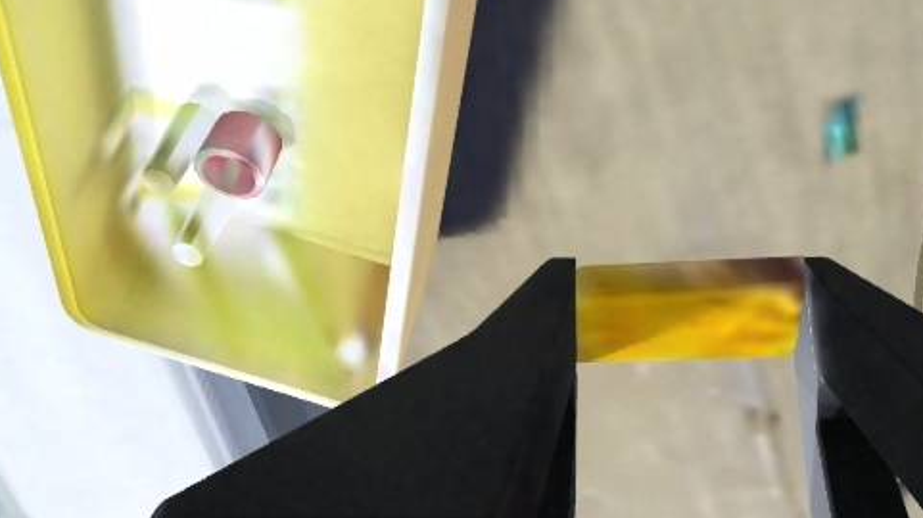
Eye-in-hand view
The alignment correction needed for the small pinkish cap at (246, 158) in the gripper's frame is 0.062 metres left and 0.014 metres down.
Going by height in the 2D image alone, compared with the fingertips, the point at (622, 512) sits lower.
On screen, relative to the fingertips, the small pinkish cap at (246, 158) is higher.
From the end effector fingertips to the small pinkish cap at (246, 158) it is 0.087 metres.
